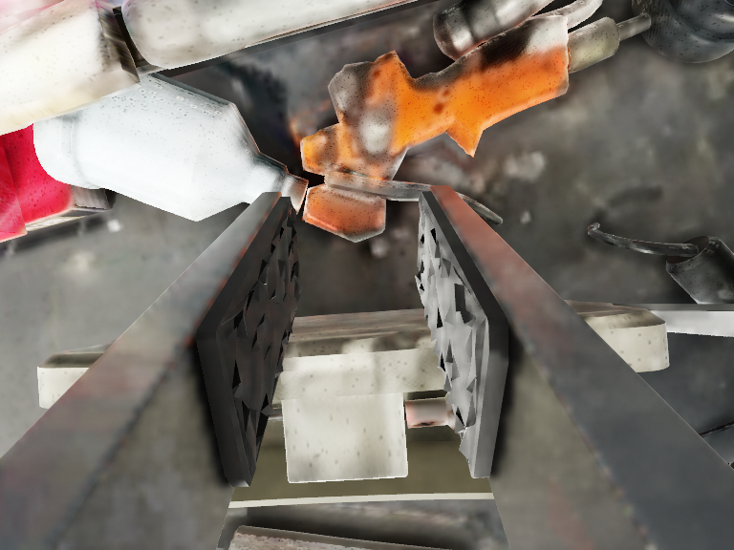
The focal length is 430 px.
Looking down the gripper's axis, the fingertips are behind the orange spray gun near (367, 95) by 120 millimetres.
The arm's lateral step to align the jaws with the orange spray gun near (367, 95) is 4 millimetres to the right.
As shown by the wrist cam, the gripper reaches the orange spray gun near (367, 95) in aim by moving up.
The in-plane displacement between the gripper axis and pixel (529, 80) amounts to 79 millimetres to the right and 30 millimetres up.
